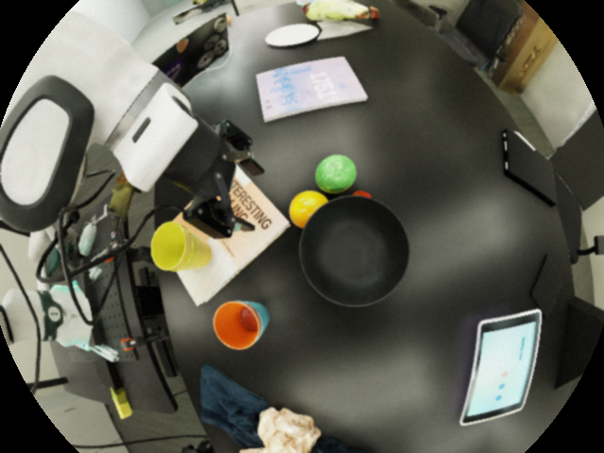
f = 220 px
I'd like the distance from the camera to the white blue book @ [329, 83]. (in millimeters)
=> 504mm
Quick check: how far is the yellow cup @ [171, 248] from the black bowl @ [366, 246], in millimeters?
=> 351mm
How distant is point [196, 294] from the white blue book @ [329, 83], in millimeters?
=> 605mm
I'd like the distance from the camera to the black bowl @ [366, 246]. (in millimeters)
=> 375mm
